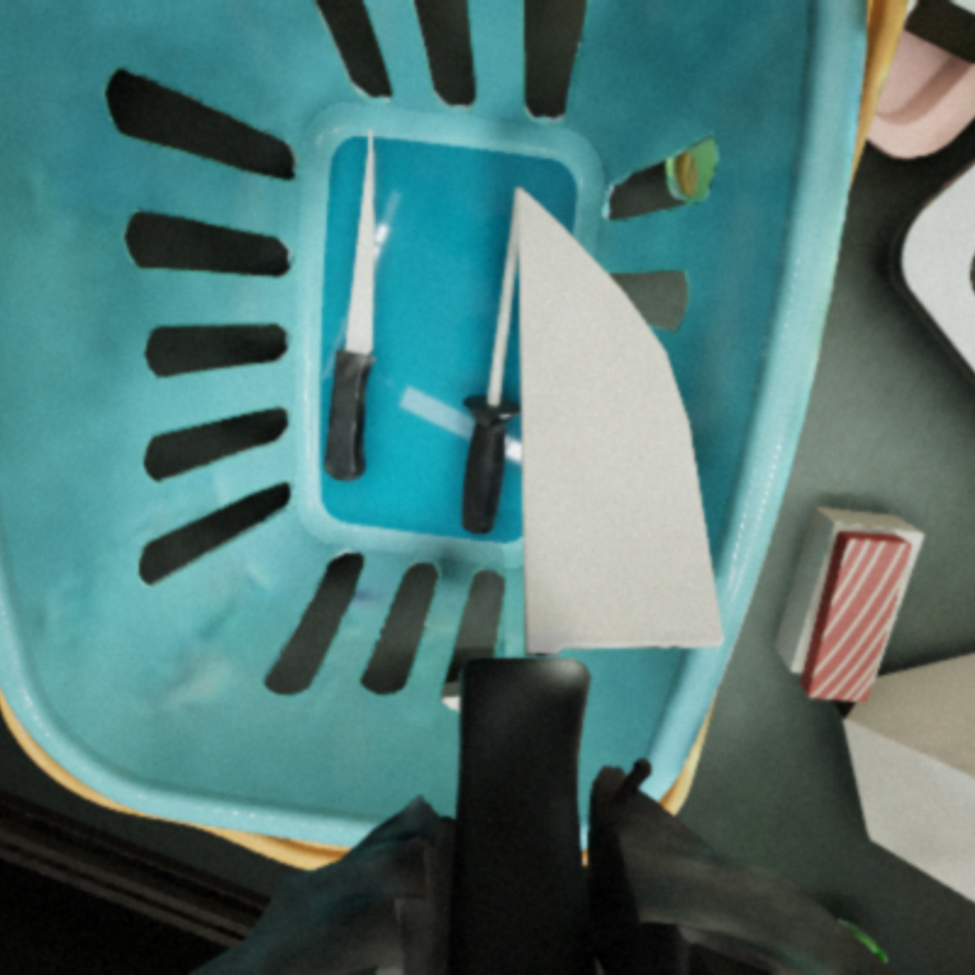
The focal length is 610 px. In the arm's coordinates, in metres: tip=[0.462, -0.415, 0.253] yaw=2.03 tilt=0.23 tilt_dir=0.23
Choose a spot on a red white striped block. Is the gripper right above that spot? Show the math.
Red white striped block: pixel (883, 564)
Going straight down, the gripper lands at: (532, 442)
Gap right in the picture ≈ 0.137 m
Gap up in the picture ≈ -0.040 m
Picture right, in the arm's axes = (cos(yaw), sin(yaw)) = (cos(2.03), sin(2.03)) = (-0.443, 0.896)
Picture up, in the arm's axes = (-sin(yaw), cos(yaw)) = (-0.896, -0.443)
Move = gap right × picture right + gap up × picture up = 0.137 × (-0.443, 0.896) + (-0.040) × (-0.896, -0.443) = (-0.025, 0.140) m
New position = tip + move = (0.462, -0.415) + (-0.025, 0.140) = (0.437, -0.275) m
Length of the move = √((-0.025)² + 0.140²) = 0.142 m
Lined up (within 0.02 m)? 0.142 ≥ 0.02, so no
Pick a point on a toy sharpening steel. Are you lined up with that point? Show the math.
Toy sharpening steel: pixel (478, 493)
Going straight down, the gripper lands at: (532, 442)
Gap right in the picture ≈ -0.022 m
Gap up in the picture ≈ -0.017 m
Picture right, in the arm's axes = (cos(yaw), sin(yaw)) = (cos(2.03), sin(2.03)) = (-0.443, 0.896)
Picture up, in the arm's axes = (-sin(yaw), cos(yaw)) = (-0.896, -0.443)
Move = gap right × picture right + gap up × picture up = -0.022 × (-0.443, 0.896) + (-0.017) × (-0.896, -0.443) = (0.025, -0.012) m
New position = tip + move = (0.462, -0.415) + (0.025, -0.012) = (0.487, -0.427) m
Length of the move = √(0.025² + (-0.012)²) = 0.028 m
Lined up (within 0.02 m)? 0.028 ≥ 0.02, so no
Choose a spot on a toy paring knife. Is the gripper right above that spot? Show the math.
Toy paring knife: pixel (349, 361)
Going straight down, the gripper lands at: (532, 442)
Gap right in the picture ≈ -0.073 m
Gap up in the picture ≈ 0.036 m
Picture right, in the arm's axes = (cos(yaw), sin(yaw)) = (cos(2.03), sin(2.03)) = (-0.443, 0.896)
Picture up, in the arm's axes = (-sin(yaw), cos(yaw)) = (-0.896, -0.443)
Move = gap right × picture right + gap up × picture up = -0.073 × (-0.443, 0.896) + 0.036 × (-0.896, -0.443) = (0.000, -0.081) m
New position = tip + move = (0.462, -0.415) + (0.000, -0.081) = (0.462, -0.496) m
Length of the move = √(0.000² + (-0.081)²) = 0.081 m
Lined up (within 0.02 m)? 0.081 ≥ 0.02, so no
